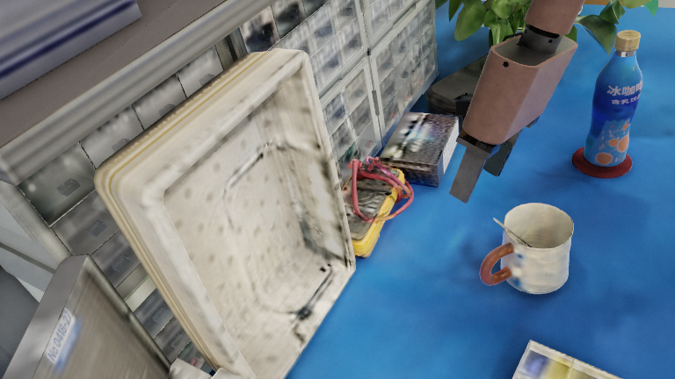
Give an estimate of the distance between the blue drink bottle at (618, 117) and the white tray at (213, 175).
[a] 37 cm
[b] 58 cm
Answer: b
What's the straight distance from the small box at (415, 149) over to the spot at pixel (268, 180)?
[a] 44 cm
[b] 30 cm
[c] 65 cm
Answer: b
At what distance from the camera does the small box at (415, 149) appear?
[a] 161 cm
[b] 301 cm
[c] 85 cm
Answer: c
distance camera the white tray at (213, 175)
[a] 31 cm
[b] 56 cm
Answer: b
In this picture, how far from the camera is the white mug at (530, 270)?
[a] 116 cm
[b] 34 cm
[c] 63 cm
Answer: c
